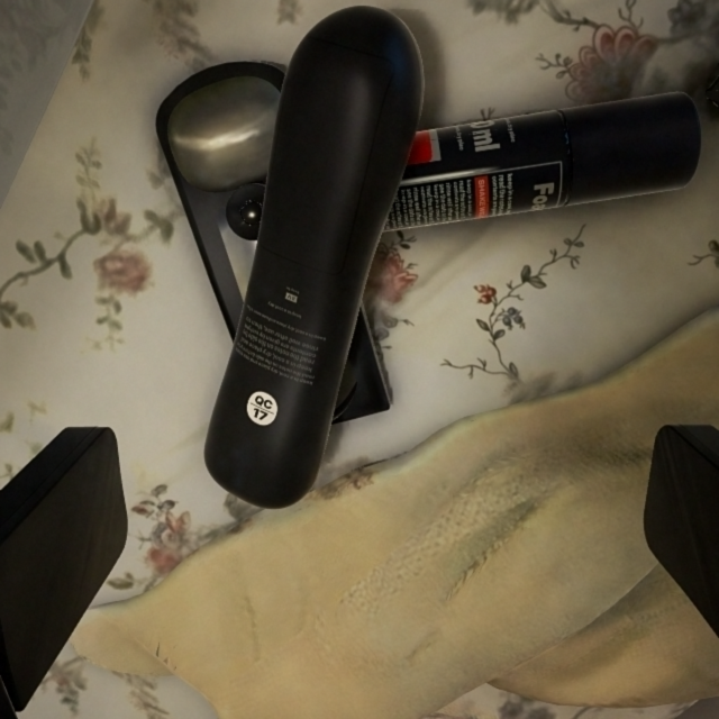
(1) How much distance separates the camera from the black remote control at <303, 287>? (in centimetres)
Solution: It's 23.2 centimeters away.
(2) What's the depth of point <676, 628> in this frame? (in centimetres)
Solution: Its depth is about 27.4 centimeters.
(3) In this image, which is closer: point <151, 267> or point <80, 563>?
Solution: Point <80, 563> is nearer the lens.
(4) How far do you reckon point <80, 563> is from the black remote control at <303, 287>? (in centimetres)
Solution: Approximately 15.4 centimeters.
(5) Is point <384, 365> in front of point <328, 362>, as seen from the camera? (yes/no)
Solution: no
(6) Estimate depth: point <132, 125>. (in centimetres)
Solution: The depth is 26.2 centimeters.
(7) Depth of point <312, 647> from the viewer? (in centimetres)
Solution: It's roughly 27.8 centimeters from the lens.
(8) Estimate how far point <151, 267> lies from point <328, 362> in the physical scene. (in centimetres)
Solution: ~9.8 centimeters
